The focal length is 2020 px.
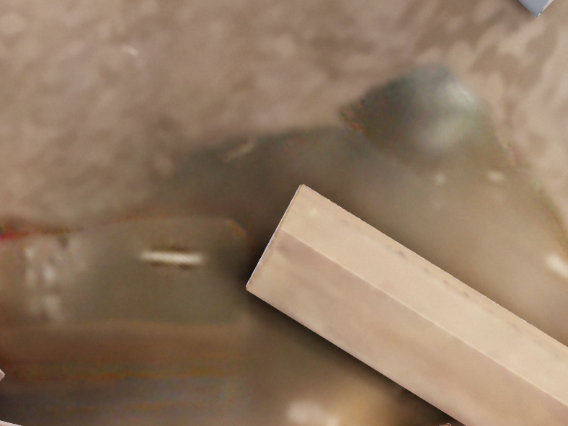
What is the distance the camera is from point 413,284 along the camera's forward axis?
0.926 m

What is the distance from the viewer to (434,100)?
0.985 m

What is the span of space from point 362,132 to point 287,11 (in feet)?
0.228

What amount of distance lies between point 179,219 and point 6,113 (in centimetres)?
9.9

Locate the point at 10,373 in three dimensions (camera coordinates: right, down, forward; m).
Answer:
(-0.132, 0.077, 0.974)

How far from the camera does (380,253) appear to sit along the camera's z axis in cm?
93.0

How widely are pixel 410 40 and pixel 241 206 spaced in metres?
0.116

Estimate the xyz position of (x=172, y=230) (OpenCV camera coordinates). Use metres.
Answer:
(-0.054, 0.008, 0.980)

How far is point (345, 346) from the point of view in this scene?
958 millimetres

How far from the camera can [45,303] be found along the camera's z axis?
38.46 inches

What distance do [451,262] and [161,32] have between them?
0.592ft

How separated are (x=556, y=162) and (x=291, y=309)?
0.150 metres

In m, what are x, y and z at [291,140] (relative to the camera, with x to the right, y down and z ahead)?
(0.004, -0.035, 0.983)

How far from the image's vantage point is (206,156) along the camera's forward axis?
3.224 ft

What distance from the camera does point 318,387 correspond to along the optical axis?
0.973 metres

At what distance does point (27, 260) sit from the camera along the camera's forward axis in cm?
97.8

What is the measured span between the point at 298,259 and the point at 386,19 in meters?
0.137

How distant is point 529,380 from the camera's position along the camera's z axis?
0.918 metres
